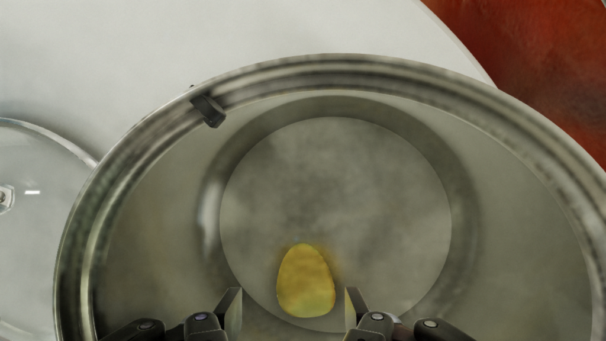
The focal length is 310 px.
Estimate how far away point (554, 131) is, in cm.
7.1
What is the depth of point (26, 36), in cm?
18.0
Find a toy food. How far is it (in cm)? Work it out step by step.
Position in the image: (298, 279)
Edge pixels: (276, 280), (333, 280)
Span in the image = 333 - 276 = 57 px
True span ≈ 3.3 cm
Distance from the camera = focal length * true span / span in the image = 310 * 3.3 / 57 = 17.9 cm
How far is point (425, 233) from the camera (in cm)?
17.8
